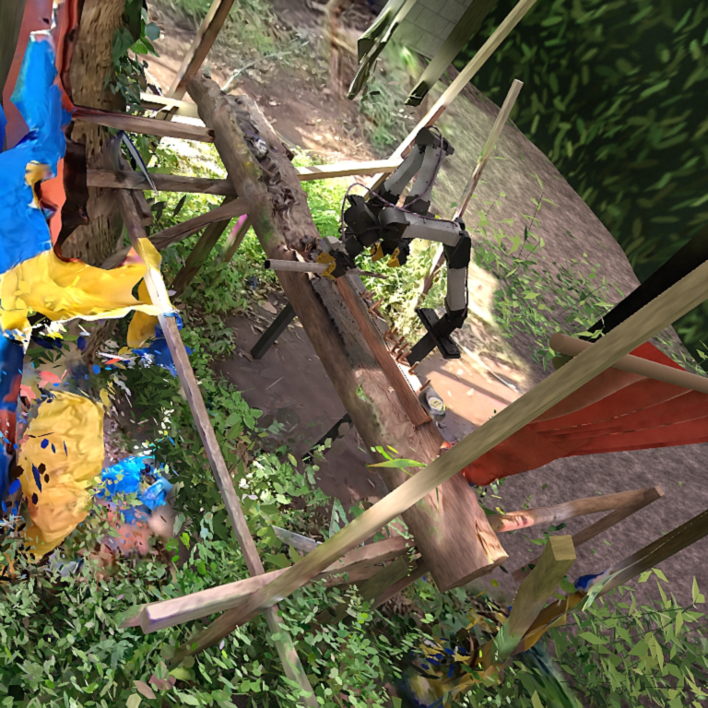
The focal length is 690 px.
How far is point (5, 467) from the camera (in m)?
1.912
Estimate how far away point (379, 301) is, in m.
2.107
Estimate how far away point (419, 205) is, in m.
2.306
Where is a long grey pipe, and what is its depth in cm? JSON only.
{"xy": [273, 265], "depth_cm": 182.6}
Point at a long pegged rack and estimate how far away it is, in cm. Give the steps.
Pixel: (368, 325)
Endpoints: (375, 353), (405, 336)
Size in pixels = sqrt((405 - 375)^2 + (353 - 336)^2) = 34 px
True size ≈ 10.7 cm
Depth = focal length * true size / size in pixels = 690 * 10.7 / 34 = 217.1 cm
